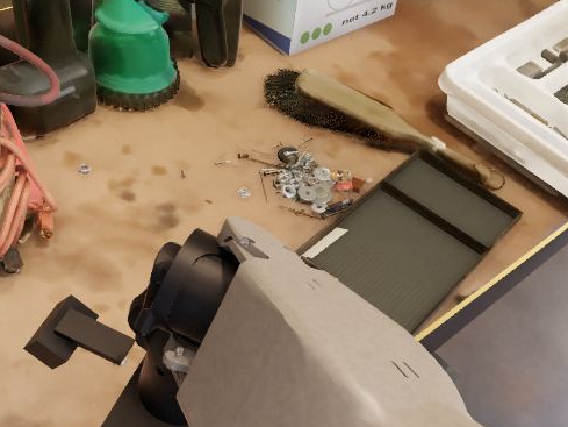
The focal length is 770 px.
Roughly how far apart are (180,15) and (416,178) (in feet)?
1.284

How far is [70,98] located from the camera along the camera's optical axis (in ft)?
2.903

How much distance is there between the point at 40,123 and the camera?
87.3 cm

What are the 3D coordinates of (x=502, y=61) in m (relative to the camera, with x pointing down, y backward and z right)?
(-0.211, -1.069, 0.304)

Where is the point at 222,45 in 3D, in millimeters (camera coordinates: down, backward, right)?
(-180, -880, -64)

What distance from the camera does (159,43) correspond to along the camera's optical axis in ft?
3.022

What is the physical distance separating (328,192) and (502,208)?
0.212 meters

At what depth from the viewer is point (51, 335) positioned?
1.749 ft

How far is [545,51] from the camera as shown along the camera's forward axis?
3.747 feet

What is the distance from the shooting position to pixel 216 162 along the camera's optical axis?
2.935 ft

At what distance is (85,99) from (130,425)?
0.481 m

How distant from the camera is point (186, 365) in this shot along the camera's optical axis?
42.5 cm

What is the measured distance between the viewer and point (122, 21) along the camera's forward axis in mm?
880

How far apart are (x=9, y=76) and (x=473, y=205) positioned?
0.525 m
